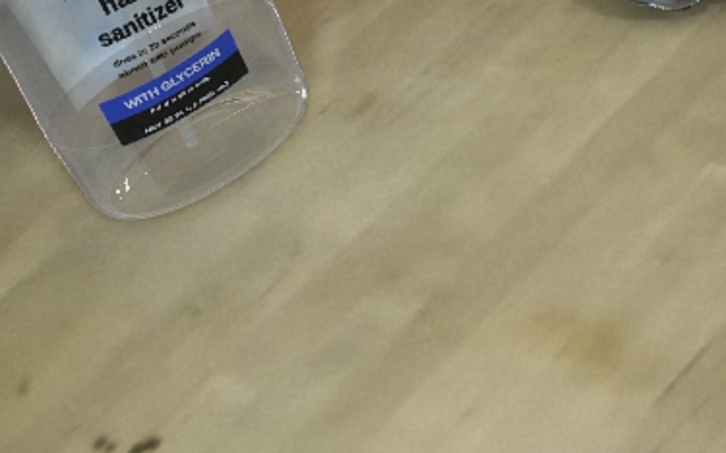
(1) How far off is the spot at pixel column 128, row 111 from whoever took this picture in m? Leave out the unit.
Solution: 0.503
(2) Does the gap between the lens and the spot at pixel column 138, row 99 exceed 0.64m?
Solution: No
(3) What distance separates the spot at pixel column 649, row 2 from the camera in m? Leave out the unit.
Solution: 0.529
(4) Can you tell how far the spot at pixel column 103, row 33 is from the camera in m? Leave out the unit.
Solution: 0.481
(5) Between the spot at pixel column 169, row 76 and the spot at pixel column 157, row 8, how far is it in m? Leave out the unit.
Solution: 0.027
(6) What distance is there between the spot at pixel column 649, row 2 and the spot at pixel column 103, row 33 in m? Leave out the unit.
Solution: 0.209
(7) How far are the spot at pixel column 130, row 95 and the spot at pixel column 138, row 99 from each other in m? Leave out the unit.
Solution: 0.003
